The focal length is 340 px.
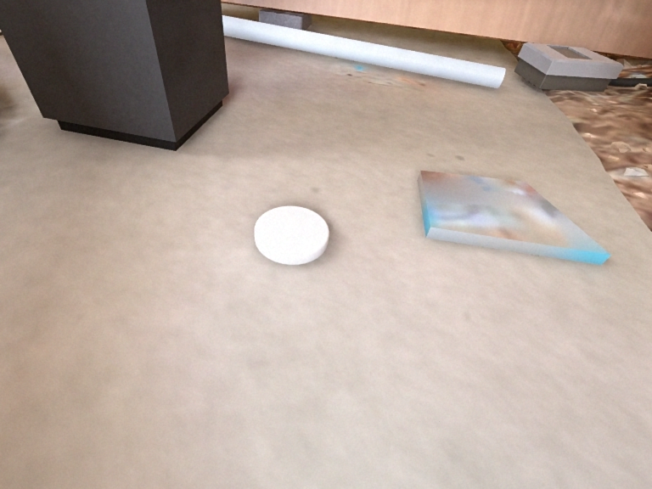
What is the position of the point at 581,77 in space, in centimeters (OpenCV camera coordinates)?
(38.1, -24.8, 50.1)

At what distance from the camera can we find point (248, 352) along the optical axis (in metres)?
0.162

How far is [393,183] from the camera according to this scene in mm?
284

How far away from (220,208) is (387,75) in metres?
0.372

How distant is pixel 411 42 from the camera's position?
649mm

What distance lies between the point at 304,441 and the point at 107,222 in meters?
0.178

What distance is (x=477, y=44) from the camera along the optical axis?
0.701 m

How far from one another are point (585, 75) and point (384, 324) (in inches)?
21.82

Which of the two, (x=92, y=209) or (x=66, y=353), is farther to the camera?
(x=92, y=209)

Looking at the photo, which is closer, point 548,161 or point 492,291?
point 492,291

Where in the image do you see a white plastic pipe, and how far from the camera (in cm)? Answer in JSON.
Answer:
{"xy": [385, 57], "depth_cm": 49.9}

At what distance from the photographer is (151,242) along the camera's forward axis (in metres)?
0.207

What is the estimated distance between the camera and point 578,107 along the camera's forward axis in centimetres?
46.5

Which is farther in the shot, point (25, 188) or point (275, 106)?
point (275, 106)

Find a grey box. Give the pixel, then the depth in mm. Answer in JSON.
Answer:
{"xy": [558, 68], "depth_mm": 482}

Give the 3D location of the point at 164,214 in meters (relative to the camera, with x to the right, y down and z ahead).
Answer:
(-0.109, -0.020, 0.226)

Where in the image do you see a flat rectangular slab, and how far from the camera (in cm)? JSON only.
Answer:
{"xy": [503, 214], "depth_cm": 25.0}

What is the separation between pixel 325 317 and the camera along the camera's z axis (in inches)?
7.13

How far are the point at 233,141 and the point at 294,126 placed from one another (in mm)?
66

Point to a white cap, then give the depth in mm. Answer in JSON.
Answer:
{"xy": [275, 242], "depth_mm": 204}

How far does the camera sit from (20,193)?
22.6 centimetres
